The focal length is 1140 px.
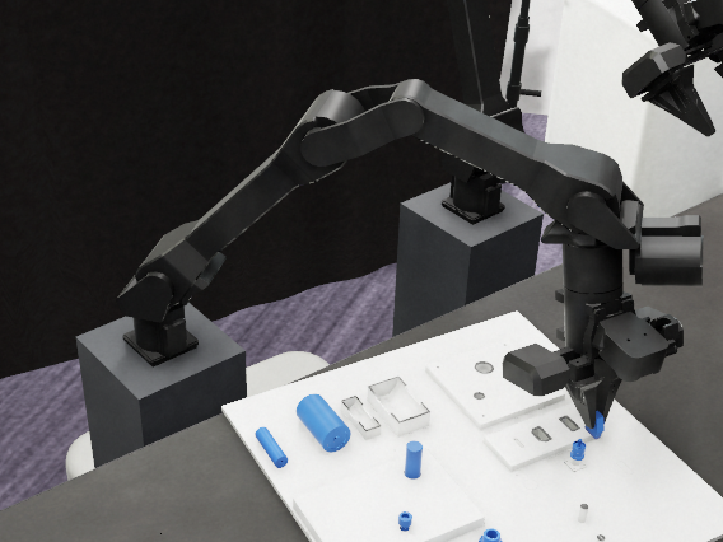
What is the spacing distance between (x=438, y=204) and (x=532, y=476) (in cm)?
54.3

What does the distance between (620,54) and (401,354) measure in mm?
1652

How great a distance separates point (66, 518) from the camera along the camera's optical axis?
1.071 m

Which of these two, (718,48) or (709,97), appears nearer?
(718,48)

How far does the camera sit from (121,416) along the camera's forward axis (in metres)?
1.280

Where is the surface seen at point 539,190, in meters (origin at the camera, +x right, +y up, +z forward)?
(0.163, 0.074, 1.043)

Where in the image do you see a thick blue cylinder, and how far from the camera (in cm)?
[309, 415], 115.3 cm

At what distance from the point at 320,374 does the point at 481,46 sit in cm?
48.6

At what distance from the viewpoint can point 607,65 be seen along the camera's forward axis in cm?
276.3

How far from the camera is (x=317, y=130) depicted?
105.1 cm

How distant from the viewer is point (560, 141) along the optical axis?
3.010 metres

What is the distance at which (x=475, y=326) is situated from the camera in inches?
52.52

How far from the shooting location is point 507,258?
1559mm

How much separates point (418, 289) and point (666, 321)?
57.8 centimetres

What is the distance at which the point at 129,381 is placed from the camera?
124.4 centimetres

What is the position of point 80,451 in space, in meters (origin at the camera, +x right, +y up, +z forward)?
(-0.469, -0.301, 1.889)

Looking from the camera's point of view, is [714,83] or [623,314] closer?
[623,314]

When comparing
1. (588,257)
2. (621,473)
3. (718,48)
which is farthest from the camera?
(718,48)
